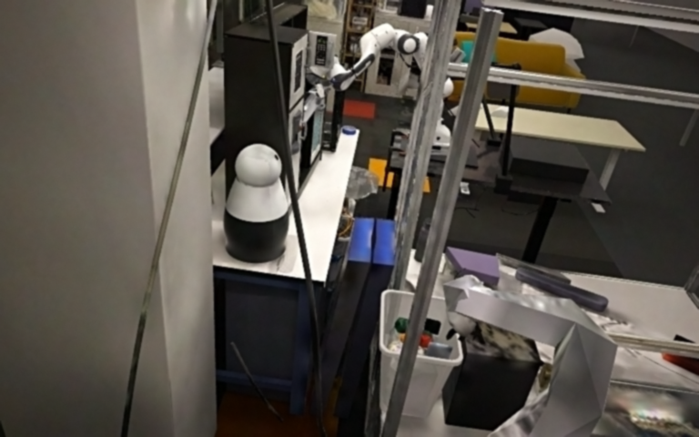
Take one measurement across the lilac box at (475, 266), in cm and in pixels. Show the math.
Real size ≈ 23.4 cm
Edge pixels: (450, 261), (498, 271)
Apparent size = √((498 - 450)² + (271 - 261)²) = 49 px
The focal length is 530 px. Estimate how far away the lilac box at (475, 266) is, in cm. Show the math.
Depth = focal length · real size / apparent size = 530 · 23.4 / 49 = 253.1 cm
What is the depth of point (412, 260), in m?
2.708
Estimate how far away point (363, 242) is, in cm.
230.1
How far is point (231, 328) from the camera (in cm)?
256.8
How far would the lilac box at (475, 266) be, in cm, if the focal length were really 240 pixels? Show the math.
Depth = focal length · real size / apparent size = 240 · 23.4 / 49 = 114.6 cm
